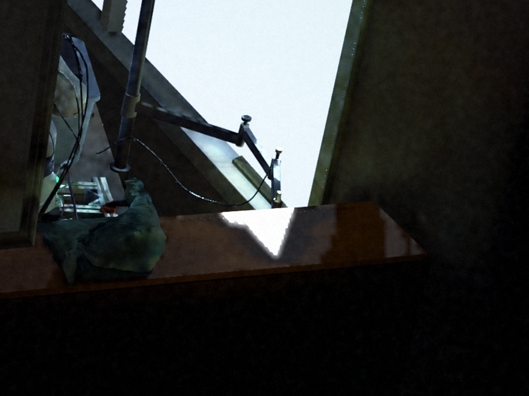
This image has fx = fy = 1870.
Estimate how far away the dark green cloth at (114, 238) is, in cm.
377.3
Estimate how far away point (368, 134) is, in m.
4.45
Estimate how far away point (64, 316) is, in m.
3.72
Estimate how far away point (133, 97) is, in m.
4.98
